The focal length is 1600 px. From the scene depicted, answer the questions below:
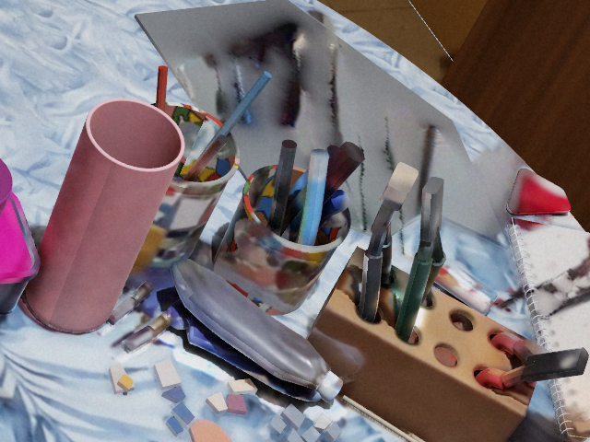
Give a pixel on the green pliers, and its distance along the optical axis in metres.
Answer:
[419,283], 1.224 metres

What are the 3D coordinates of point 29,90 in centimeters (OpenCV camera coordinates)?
(-23.6, -11.6, 142.8)

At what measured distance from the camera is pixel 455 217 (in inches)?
59.57

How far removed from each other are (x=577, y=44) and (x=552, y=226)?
0.637 m

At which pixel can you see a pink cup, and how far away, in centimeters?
[81,294], 121.9 centimeters

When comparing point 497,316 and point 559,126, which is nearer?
point 497,316

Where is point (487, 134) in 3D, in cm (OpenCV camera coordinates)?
(19.6, -8.8, 163.2)

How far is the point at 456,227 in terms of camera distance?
1.511 meters

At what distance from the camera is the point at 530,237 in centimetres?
152.4

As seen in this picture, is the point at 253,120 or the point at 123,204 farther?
the point at 253,120

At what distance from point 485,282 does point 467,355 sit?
0.200m

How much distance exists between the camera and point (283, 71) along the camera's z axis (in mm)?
1570

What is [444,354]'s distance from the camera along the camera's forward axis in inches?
53.46

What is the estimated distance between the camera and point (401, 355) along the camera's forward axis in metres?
1.266

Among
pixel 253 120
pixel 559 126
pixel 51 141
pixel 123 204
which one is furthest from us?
pixel 559 126

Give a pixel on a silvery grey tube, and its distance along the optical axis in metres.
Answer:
(279,361), 1.248 metres

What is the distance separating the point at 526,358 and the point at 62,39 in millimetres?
539

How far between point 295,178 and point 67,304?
23.5 centimetres

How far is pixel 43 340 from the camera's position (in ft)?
4.072

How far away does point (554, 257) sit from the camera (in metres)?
1.516
